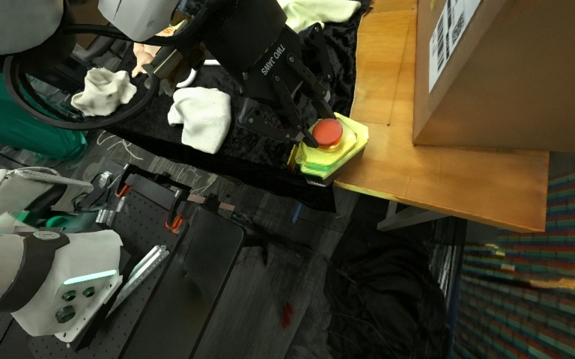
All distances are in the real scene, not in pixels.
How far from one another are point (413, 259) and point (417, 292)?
15.7 centimetres

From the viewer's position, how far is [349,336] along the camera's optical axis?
3.151ft

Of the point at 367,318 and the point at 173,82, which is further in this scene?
the point at 367,318

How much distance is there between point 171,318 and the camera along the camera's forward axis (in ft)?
1.334

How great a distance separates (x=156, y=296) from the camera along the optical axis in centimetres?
43.3

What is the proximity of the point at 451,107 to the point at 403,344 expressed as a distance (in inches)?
46.58

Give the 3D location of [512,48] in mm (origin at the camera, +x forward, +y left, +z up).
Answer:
(165, -198, 116)

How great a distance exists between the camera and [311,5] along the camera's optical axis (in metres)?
0.458

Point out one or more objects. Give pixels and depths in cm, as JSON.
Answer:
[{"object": "emergency stop button", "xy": [330, 159], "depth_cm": 26.3}, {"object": "white towel", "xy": [197, 102], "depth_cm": 44.7}]

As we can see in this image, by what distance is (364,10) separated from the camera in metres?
0.464

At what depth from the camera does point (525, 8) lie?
139mm

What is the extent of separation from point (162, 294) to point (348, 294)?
95.0 cm

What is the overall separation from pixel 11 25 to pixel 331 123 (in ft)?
0.858

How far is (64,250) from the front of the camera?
347 mm

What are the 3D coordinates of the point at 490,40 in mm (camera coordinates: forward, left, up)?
(163, -177, 122)

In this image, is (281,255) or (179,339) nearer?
(179,339)

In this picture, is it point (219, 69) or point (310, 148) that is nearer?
point (310, 148)

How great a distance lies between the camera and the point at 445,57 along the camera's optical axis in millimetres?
232
